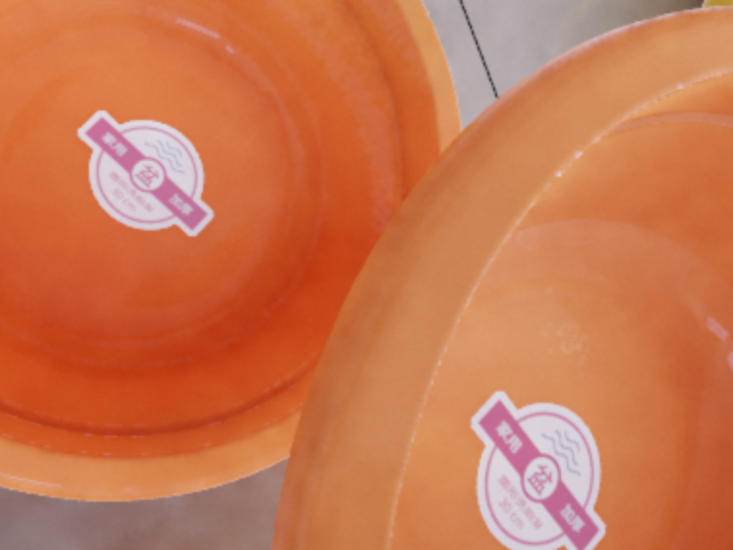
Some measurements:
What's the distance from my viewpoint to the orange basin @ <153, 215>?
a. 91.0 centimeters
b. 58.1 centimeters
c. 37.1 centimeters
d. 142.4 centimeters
c
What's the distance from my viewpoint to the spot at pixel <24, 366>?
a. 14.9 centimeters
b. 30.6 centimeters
b
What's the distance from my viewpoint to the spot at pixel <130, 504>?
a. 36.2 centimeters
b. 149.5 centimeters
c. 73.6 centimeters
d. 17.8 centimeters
a
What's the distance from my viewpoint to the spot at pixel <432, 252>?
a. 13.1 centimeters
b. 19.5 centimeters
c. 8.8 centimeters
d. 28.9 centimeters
a
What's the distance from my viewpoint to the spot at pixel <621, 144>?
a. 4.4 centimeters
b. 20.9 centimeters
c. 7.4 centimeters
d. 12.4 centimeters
b
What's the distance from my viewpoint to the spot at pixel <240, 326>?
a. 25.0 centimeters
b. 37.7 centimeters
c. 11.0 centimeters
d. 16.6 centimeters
b
